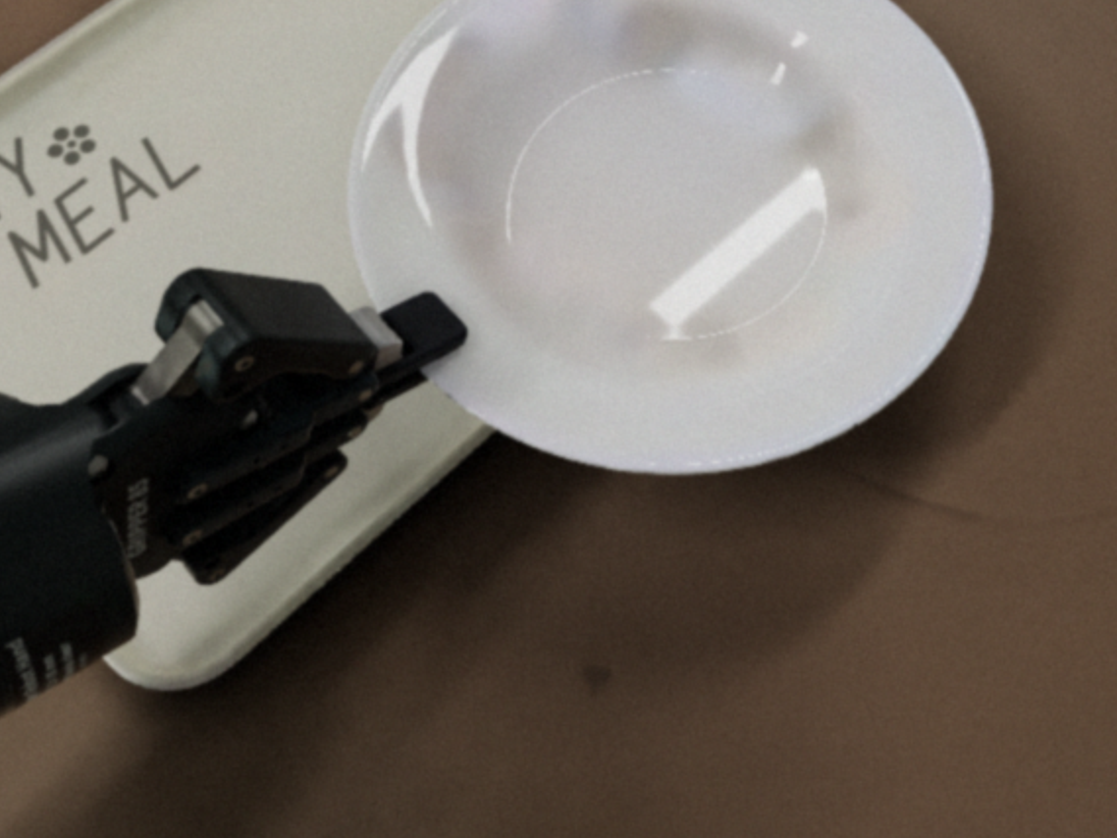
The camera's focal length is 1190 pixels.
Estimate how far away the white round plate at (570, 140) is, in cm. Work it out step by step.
Real size ~ 22.4 cm
Edge pixels: (347, 199), (991, 199)
Size in pixels = 991 - 347 = 644 px
Distance = focal length * real size / size in pixels = 1190 * 22.4 / 644 = 41.4 cm
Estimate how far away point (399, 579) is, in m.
0.437
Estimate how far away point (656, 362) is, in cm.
40.7
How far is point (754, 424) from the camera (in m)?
0.380
